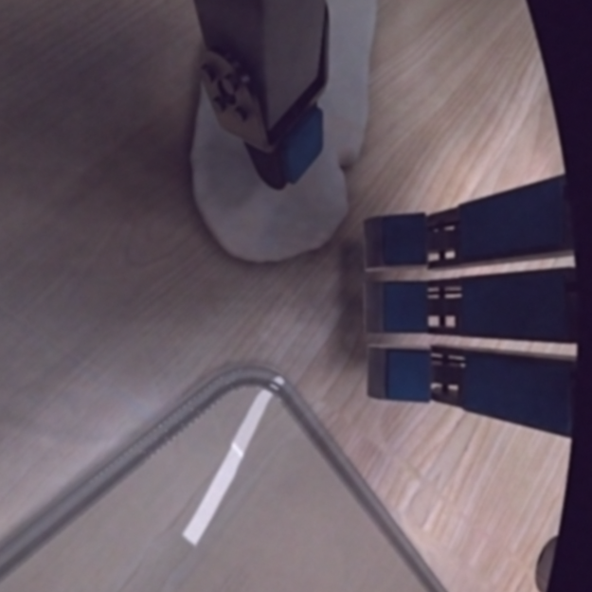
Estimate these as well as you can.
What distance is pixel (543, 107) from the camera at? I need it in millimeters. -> 226
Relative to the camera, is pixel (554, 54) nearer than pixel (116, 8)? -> Yep
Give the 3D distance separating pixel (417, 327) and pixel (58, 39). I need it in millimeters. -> 188
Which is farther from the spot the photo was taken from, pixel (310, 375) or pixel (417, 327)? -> pixel (310, 375)
